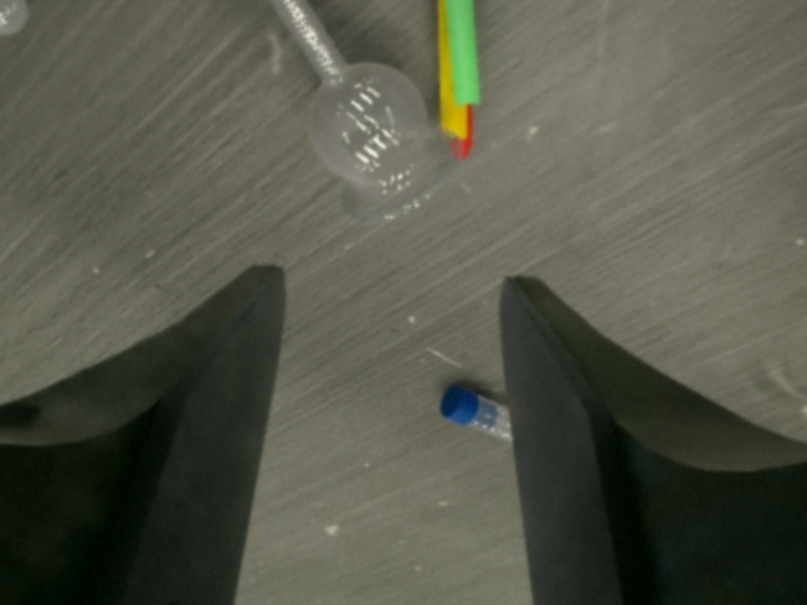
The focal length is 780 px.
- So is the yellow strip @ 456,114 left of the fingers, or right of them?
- The yellow strip @ 456,114? right.
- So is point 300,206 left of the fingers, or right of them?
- Point 300,206? left.
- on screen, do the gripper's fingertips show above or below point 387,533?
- The gripper's fingertips appear above point 387,533 in the shot.
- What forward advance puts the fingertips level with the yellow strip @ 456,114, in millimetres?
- Something like 67 millimetres.
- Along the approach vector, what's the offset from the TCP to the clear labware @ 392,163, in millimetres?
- 42 millimetres.
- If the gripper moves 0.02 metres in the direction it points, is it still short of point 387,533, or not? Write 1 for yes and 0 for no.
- 1
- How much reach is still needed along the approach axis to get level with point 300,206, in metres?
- 0.07 metres more.
